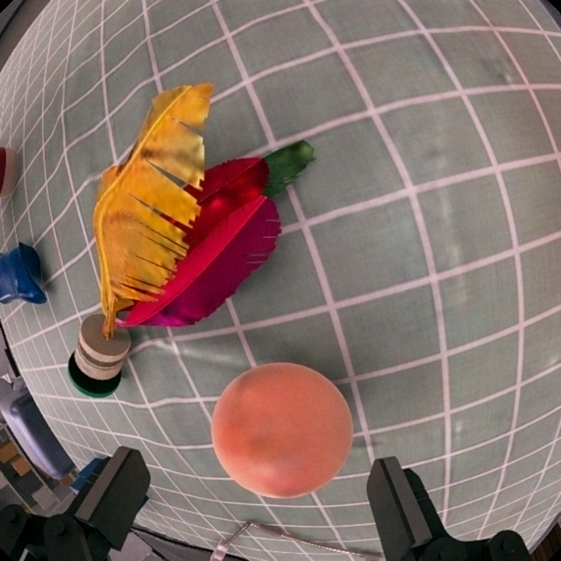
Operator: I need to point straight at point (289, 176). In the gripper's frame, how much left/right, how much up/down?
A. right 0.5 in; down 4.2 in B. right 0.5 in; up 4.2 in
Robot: B.
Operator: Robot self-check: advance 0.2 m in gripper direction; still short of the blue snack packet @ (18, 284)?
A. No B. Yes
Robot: A.
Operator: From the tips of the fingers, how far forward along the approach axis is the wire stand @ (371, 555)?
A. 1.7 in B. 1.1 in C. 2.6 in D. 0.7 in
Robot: B.
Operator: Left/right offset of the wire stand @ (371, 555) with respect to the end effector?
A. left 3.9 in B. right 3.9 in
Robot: B.
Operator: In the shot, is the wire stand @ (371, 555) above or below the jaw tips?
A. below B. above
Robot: A.
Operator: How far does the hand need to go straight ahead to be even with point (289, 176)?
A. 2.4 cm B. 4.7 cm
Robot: B.
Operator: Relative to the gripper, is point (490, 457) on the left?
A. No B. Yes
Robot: A.
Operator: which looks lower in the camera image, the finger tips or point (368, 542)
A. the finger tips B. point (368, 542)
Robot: B.
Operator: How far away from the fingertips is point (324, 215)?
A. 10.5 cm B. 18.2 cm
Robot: A.
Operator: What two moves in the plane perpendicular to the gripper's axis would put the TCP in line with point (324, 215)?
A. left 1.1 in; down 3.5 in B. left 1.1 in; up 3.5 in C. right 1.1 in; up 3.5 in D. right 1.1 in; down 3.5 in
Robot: C.
